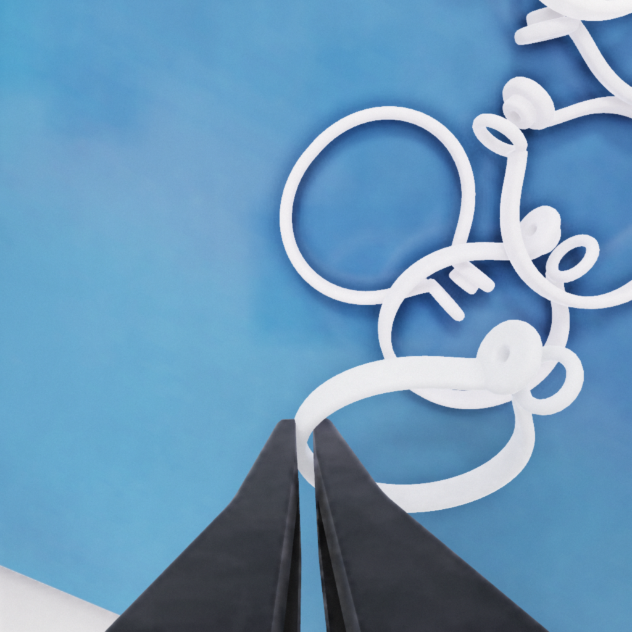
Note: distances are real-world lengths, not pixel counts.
Let me check the distance from the spot at pixel column 577, row 78 to the spot at pixel column 533, row 98. A rough figure will do. Don't use digits.
two centimetres
dist the spot at pixel column 335, row 370 to the white plastic ring at pixel column 519, row 357? A rough figure will do. Don't use digits.
seven centimetres
How far off is the white plastic ring at pixel column 519, row 357 from whoever took this picture? A rough figure will do. Don't use digits.
nine centimetres
how far apart the spot at pixel column 94, row 479 and the spot at pixel column 112, row 65
A rough figure will do. Don't use digits.
twelve centimetres
How long would a straight line from the spot at pixel column 423, row 212 to the spot at pixel column 218, row 268 be? A rough figure will do. Don't use digits.
five centimetres
How far off is the spot at pixel column 577, row 78 from whoever took this picture? A rough figure will do. Don't use digits.
thirteen centimetres
how far away is the spot at pixel column 335, row 370 from the camera in this shot
A rough figure will do. Don't use digits.
sixteen centimetres
Camera distance of the spot at pixel column 94, row 479? A rough figure will do. Don't use digits.
eighteen centimetres
